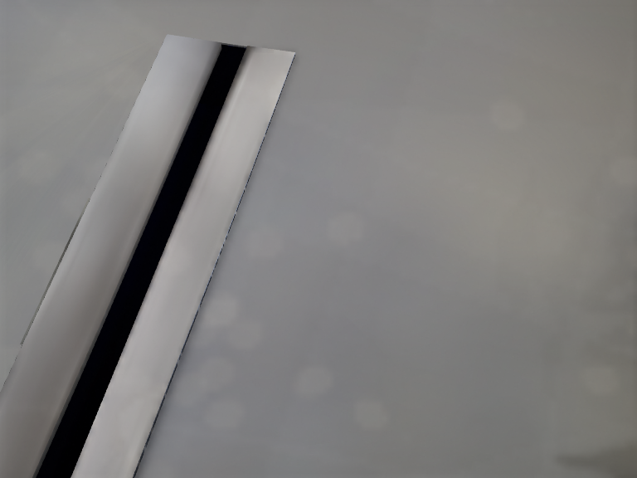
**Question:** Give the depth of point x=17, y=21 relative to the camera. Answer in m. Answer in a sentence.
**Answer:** Point x=17, y=21 lies at roughly 1.50 m from the camera.

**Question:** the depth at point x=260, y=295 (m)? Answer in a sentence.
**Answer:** Point x=260, y=295 is at a depth of 1.25 m.

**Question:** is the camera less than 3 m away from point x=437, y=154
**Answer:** yes

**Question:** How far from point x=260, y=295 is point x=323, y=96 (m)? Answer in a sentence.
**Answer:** The actual distance between point x=323, y=96 and point x=260, y=295 is close to 0.27 m.

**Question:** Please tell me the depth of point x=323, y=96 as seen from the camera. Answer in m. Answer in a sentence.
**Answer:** The distance from the camera to point x=323, y=96 is 1.41 m.

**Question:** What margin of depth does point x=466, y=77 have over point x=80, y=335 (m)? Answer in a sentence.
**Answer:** Depth-wise, point x=466, y=77 exceeds point x=80, y=335 by 0.20 m.

